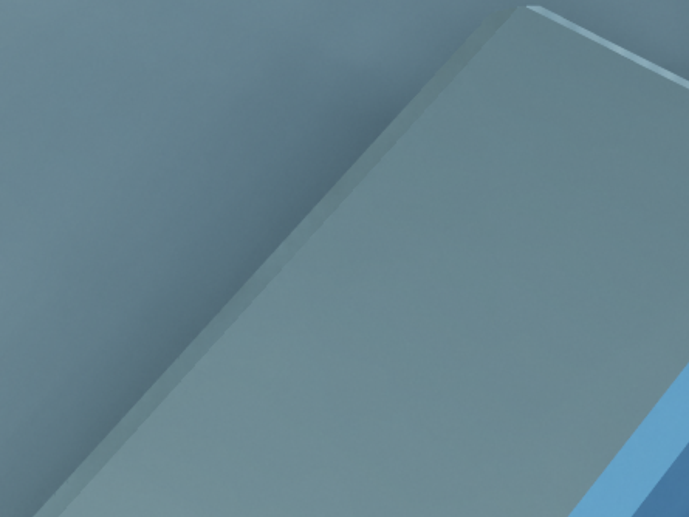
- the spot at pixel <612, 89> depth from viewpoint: 41 cm
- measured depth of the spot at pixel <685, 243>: 39 cm
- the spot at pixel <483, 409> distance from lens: 38 cm
